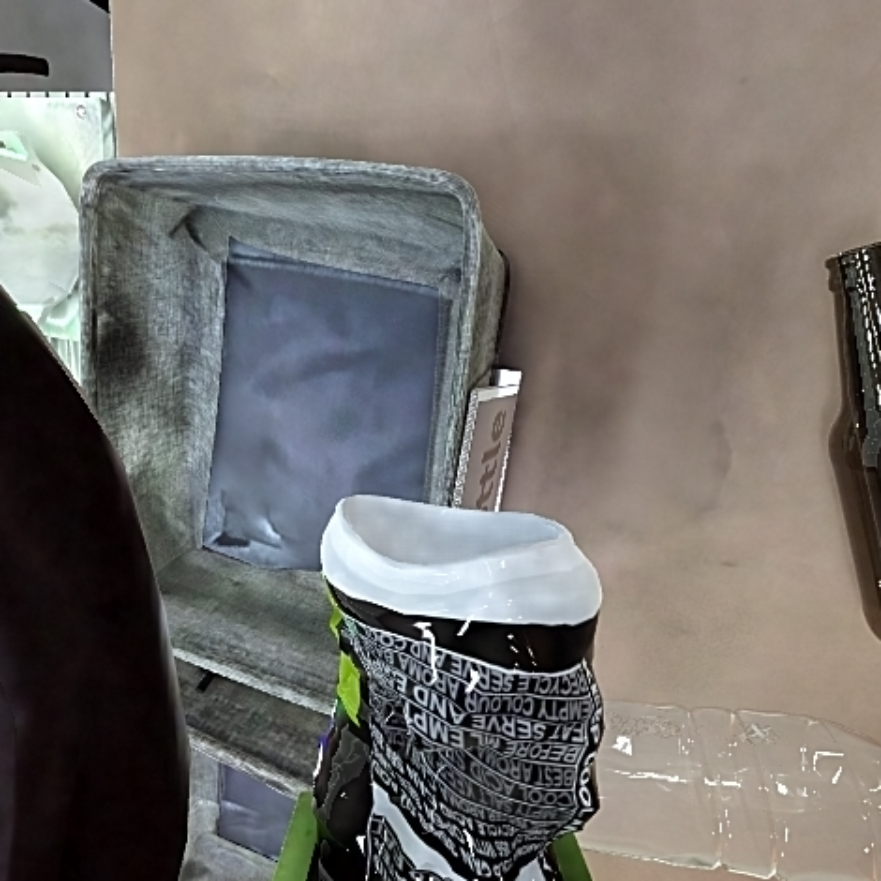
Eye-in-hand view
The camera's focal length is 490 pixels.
Tell me whether the clear plastic bottle at pixel (831, 793) is left or right of the end effector.

right

Relative to my fingertips, how far to the side is the bottle sign at pixel (486, 493) (inches)?

right 1.4

Say the depth of the bottle sign at pixel (486, 493). Give it in inches. Digits only.

10.9

In the approach direction, what's the distance between the fingertips and the clear plastic bottle at pixel (831, 793) (inches)? Digits only.

4.7

